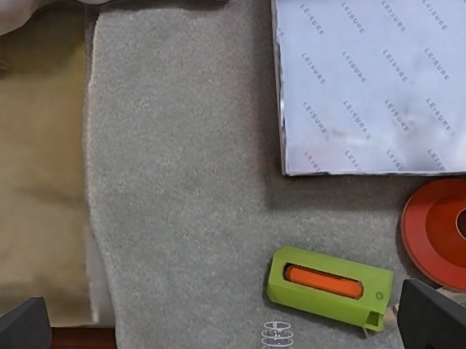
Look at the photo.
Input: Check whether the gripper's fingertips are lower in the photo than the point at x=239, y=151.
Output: yes
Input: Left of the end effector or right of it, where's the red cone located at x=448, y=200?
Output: right
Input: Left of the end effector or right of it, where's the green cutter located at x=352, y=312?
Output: right
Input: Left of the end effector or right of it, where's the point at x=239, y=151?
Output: right
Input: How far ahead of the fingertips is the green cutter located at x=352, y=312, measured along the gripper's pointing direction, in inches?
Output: 4 inches
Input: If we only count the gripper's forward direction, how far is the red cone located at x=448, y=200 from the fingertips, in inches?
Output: 6 inches
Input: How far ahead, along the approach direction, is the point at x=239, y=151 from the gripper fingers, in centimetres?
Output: 19 centimetres
